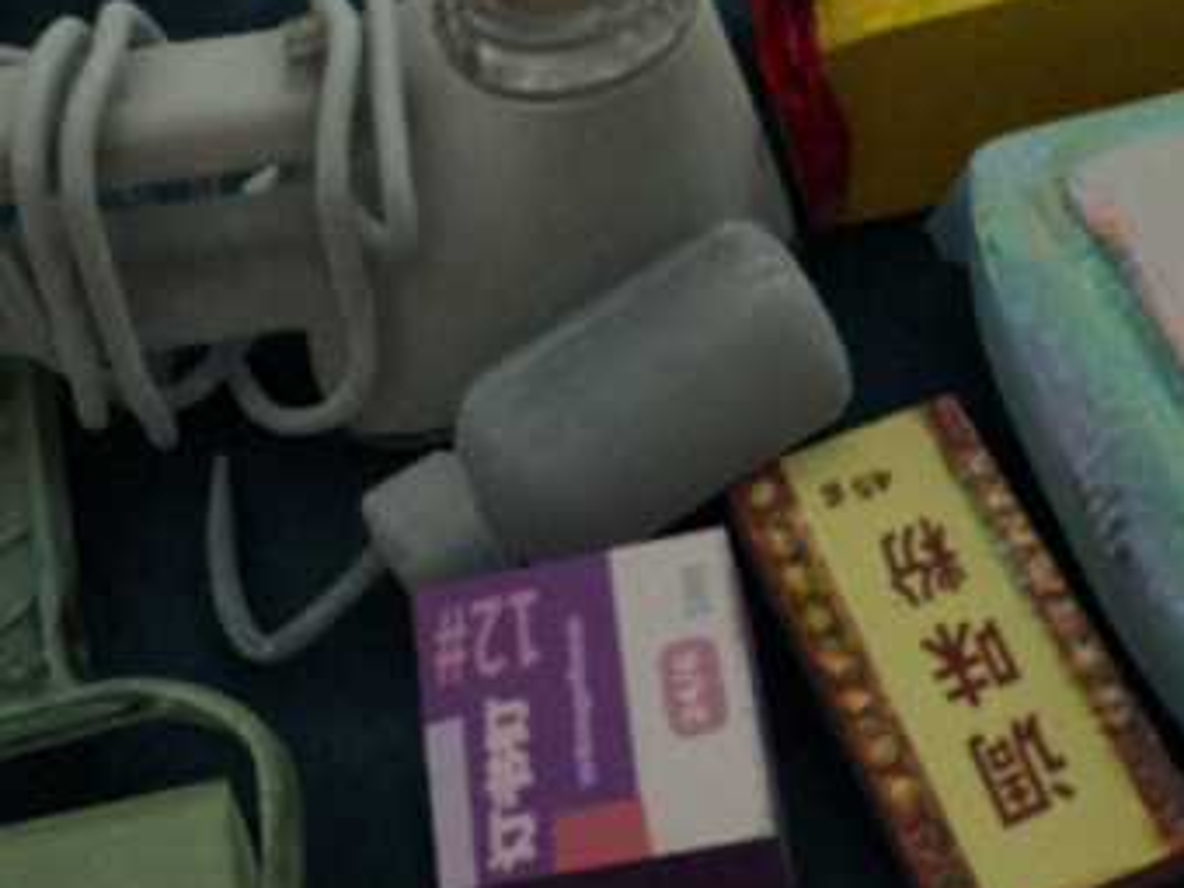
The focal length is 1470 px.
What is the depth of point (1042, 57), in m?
0.36
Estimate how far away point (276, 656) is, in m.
0.34
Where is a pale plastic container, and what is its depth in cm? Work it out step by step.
Position in the image: (618, 395)
Opposite edges: (477, 510), (815, 296)
Apparent size = √((815 - 477)² + (510 - 296)²) = 400 px
Real size ≈ 8.7 cm
Depth = focal length · real size / apparent size = 1470 · 8.7 / 400 = 32.0 cm
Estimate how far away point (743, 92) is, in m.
0.35
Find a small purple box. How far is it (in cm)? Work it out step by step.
Position in the image: (621, 830)
Opposite edges: (429, 776), (765, 715)
Apparent size = √((765 - 429)² + (776 - 715)²) = 341 px
Real size ≈ 6.6 cm
Depth = focal length · real size / apparent size = 1470 · 6.6 / 341 = 28.5 cm
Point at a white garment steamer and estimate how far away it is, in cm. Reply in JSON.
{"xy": [137, 381], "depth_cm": 33.8}
